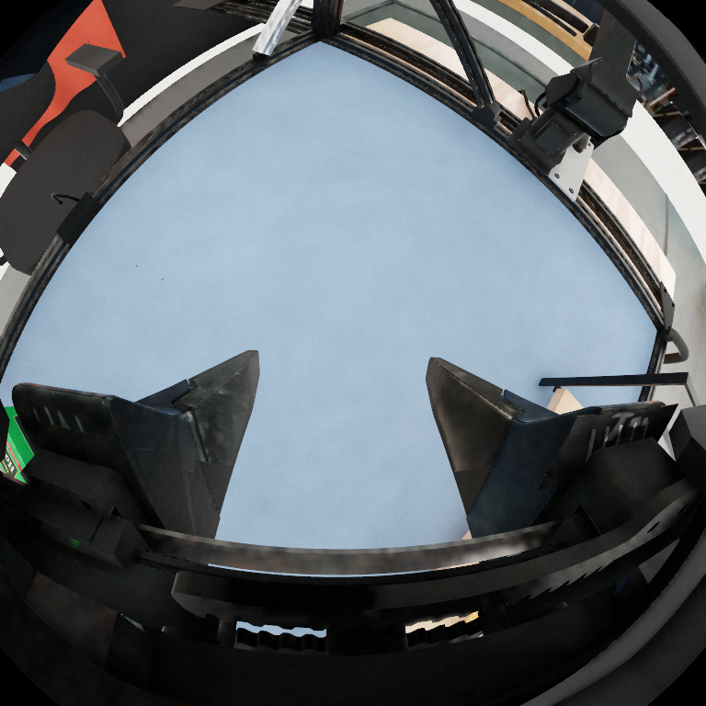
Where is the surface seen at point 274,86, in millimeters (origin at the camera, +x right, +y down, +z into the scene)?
(-102, -345, 299)

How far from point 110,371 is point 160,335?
2.71 inches

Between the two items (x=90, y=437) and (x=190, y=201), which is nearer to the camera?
(x=90, y=437)

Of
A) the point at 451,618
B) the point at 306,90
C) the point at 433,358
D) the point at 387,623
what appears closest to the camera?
the point at 387,623

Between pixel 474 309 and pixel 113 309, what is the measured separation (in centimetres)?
37.1

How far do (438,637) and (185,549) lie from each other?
4.8 cm

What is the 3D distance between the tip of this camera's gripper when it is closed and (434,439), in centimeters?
20.9

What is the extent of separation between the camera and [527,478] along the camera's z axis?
5.7 cm

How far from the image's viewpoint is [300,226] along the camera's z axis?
288 millimetres

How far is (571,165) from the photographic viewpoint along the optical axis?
13.06 inches

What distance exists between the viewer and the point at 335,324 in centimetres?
28.5

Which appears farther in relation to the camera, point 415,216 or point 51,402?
point 415,216

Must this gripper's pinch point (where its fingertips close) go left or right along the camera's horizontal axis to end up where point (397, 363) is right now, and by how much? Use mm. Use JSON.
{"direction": "right", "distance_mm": 44}

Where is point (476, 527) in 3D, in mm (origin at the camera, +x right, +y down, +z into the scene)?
(34, 48, 74)

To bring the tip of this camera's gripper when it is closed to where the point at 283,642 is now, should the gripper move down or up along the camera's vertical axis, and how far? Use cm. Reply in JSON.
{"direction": "down", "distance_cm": 4.3}

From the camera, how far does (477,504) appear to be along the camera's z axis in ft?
0.245

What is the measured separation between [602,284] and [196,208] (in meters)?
0.520

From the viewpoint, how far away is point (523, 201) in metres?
0.332

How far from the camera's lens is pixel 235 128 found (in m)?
0.288

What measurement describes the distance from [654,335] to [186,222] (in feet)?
2.260

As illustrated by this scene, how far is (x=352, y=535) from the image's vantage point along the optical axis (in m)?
0.270

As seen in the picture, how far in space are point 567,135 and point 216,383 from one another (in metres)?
0.441

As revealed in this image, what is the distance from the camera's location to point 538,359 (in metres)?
0.314

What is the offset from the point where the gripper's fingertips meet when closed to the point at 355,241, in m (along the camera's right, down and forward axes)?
(0.005, -0.114, 0.181)

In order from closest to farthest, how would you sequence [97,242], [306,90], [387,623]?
[387,623] → [97,242] → [306,90]

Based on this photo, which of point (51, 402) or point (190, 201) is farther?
point (190, 201)

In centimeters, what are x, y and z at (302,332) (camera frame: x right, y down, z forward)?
(-4.5, -1.8, 28.0)
